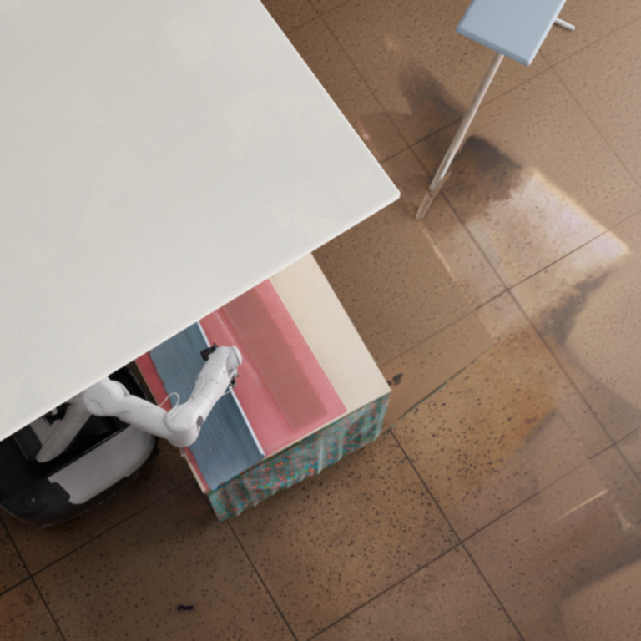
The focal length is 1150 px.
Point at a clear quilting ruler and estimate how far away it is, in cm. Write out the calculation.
Pixel: (280, 374)
Edges: (257, 369), (291, 349)
Size in the image = √((291 - 257)² + (369 - 349)²) = 39 px
True size ≈ 15.1 cm
Depth = focal length · true size / size in the image = 1150 · 15.1 / 39 = 445.3 cm
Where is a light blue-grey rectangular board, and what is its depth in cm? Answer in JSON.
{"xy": [517, 39], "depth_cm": 470.1}
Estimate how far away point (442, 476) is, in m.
5.022
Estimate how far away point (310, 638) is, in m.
4.811
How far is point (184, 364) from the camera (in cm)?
436.2
